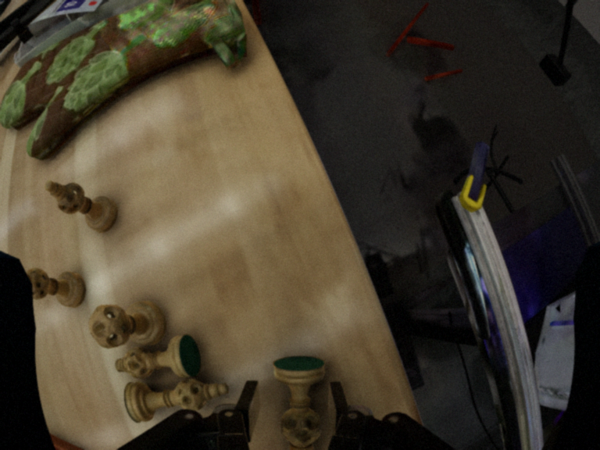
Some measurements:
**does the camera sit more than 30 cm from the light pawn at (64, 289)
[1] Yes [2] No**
2

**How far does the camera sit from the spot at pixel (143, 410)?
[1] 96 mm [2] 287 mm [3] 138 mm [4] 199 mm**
3

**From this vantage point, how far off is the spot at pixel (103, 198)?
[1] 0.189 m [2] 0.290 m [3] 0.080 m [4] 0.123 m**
1

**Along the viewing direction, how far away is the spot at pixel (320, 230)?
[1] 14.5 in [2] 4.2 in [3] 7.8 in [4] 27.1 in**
3

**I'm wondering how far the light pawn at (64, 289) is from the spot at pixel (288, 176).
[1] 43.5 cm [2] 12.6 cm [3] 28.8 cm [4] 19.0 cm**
4

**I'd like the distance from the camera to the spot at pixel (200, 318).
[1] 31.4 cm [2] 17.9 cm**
2

